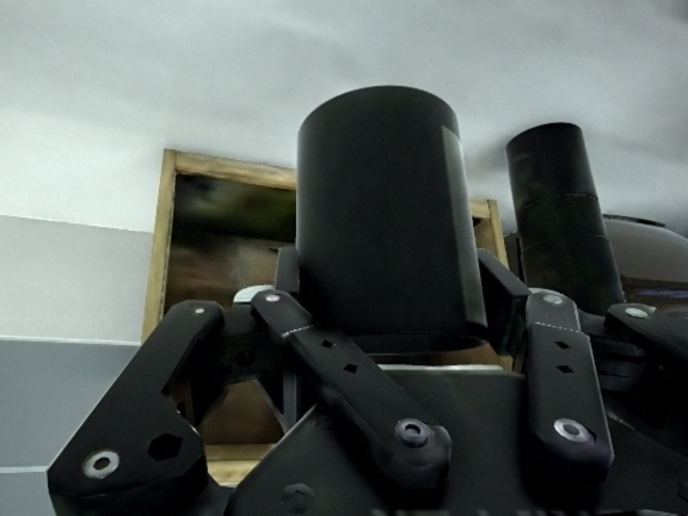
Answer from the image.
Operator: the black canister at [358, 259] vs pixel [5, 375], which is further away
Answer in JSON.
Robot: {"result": "pixel [5, 375]"}
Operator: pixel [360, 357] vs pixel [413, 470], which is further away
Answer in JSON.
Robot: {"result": "pixel [360, 357]"}
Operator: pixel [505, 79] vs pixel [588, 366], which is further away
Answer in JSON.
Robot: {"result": "pixel [505, 79]"}
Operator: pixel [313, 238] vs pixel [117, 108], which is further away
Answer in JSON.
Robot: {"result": "pixel [117, 108]"}
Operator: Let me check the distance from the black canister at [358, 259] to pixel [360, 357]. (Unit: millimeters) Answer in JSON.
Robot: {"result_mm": 46}
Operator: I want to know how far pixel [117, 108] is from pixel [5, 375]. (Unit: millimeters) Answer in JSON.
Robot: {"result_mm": 257}
